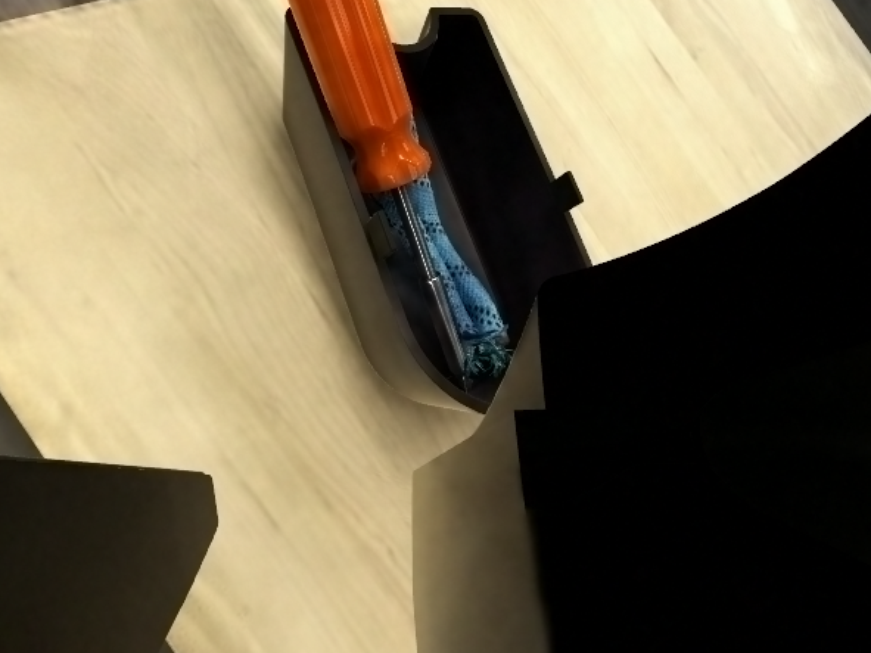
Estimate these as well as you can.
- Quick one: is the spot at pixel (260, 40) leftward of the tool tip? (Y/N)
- Y
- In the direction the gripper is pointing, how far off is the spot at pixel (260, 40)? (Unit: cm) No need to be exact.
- approx. 20 centimeters
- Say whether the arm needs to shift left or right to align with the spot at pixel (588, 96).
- right
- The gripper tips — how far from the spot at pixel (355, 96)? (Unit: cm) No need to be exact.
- approx. 13 centimeters
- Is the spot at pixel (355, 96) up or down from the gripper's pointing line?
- up
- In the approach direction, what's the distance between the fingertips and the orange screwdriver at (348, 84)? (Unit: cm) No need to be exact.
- approx. 10 centimeters
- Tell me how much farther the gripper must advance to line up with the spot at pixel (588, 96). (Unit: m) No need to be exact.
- approx. 0.28 meters
